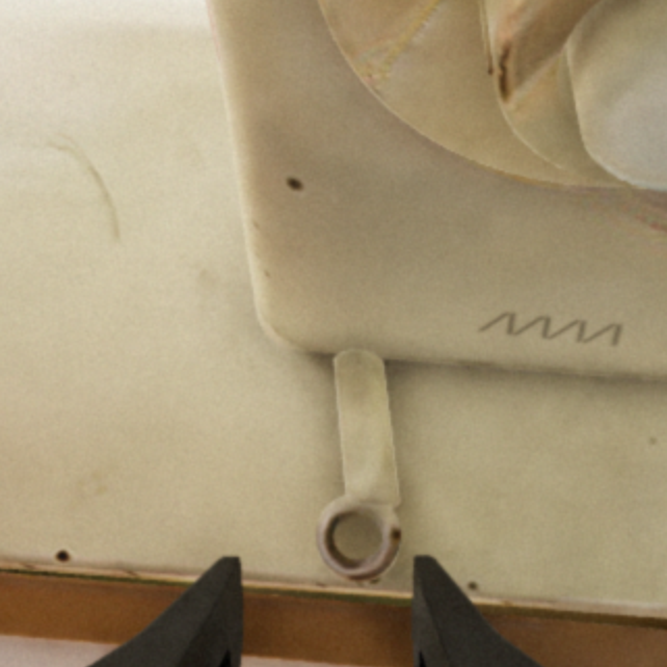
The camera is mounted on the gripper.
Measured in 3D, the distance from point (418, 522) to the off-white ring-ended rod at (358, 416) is 2 cm.
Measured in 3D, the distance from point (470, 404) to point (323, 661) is 5 cm.
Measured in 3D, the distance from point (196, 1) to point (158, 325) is 9 cm.
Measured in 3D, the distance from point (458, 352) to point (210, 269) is 5 cm.
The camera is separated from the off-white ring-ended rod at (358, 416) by 17 cm.
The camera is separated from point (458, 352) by 18 cm.
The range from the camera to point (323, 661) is 16 cm.
